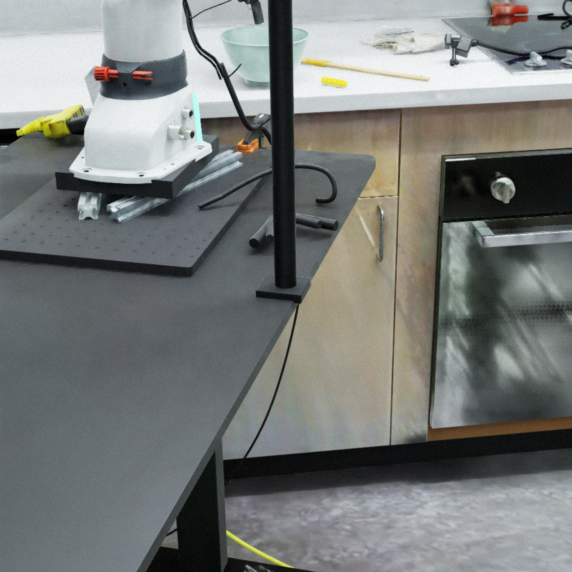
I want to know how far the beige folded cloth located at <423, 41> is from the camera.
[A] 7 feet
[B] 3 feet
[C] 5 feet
[A]
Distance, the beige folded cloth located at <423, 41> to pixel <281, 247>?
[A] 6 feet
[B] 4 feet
[B]
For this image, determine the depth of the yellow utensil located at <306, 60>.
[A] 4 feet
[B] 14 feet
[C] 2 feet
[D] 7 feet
[D]
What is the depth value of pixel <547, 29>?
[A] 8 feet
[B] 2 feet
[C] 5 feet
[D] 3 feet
[A]
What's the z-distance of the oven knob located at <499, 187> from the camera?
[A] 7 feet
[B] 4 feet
[A]
